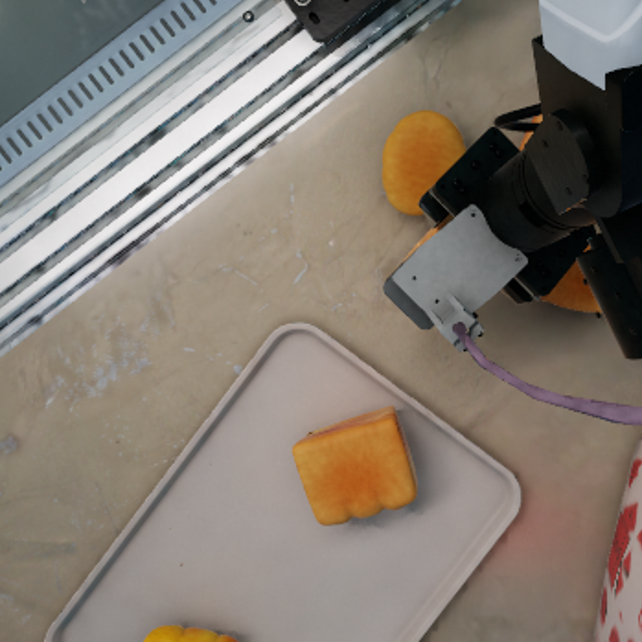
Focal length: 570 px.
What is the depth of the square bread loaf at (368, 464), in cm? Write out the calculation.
Physical size ≈ 8.8 cm
Edges: (303, 487), (409, 451)
Size in pixels = √((409 − 303)² + (487 − 451)²) = 112 px
Distance = focal length × physical size / size in pixels = 570 × 8.8 / 112 = 44.8 cm
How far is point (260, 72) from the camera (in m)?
0.483
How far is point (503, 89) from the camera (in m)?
0.487
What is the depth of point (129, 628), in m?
0.501
